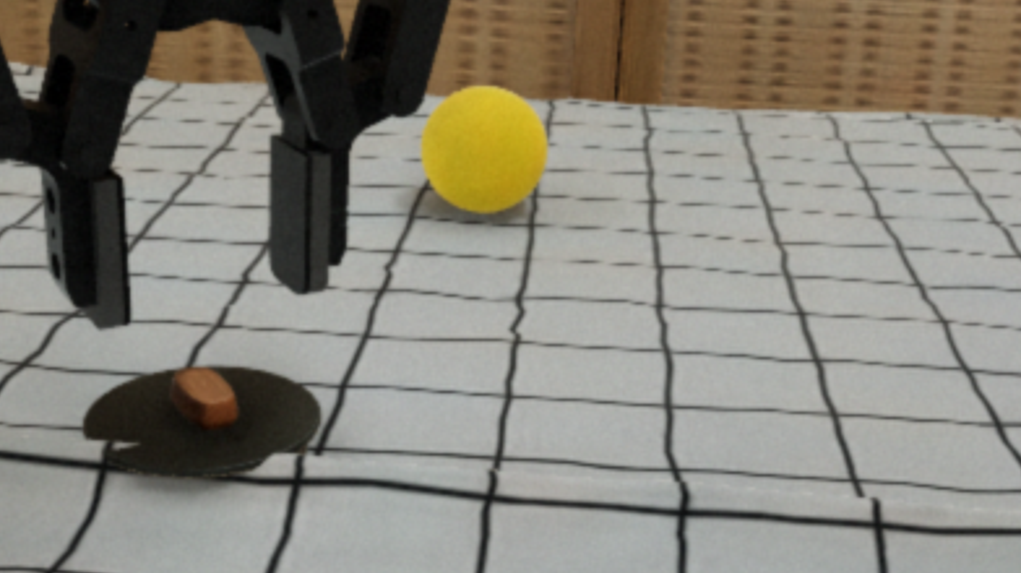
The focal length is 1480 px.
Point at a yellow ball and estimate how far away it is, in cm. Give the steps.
Pixel: (477, 144)
Opposite edges: (484, 86), (484, 212)
Span in the image = 212 - 86 = 126 px
True span ~ 4.9 cm
Depth = focal length * true span / span in the image = 1480 * 4.9 / 126 = 57.6 cm
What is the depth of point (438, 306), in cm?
49.4
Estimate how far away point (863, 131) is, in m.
0.736
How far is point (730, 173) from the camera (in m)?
0.657
